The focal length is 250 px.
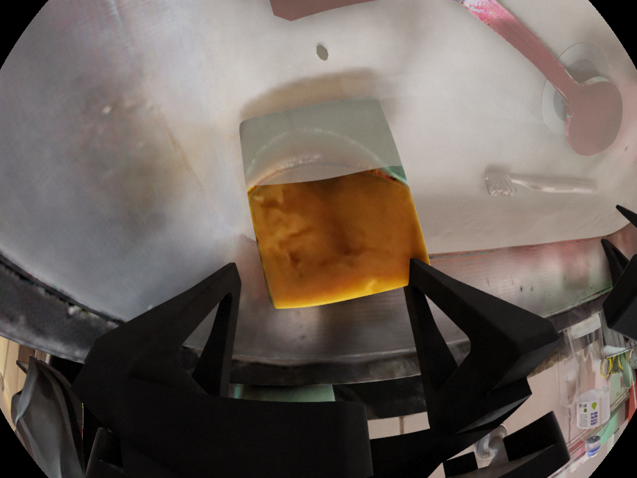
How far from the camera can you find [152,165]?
3.07 inches

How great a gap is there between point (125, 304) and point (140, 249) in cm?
2.5

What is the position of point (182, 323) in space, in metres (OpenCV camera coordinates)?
(-0.041, 0.026, 0.065)

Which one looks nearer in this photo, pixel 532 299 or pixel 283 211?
pixel 283 211

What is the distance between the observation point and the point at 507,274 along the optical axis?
173 mm

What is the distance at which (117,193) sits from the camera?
0.07m

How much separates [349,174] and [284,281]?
2.29 inches

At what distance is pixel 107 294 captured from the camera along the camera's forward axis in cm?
6.9

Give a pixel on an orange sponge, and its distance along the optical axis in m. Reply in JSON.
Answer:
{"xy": [304, 262], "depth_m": 0.115}

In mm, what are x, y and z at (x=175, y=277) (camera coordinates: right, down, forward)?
(-71, 19, 108)

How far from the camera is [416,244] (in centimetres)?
10.6

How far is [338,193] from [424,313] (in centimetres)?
6.7

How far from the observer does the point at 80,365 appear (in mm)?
109

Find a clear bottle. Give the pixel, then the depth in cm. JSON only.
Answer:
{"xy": [579, 337], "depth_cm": 18.9}

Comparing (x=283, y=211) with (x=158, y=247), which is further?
(x=283, y=211)

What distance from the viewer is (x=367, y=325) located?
0.561 ft

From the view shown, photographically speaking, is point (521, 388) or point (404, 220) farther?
point (404, 220)

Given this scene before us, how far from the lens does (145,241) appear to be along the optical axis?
8.5cm

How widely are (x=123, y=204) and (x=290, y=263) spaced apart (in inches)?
3.02
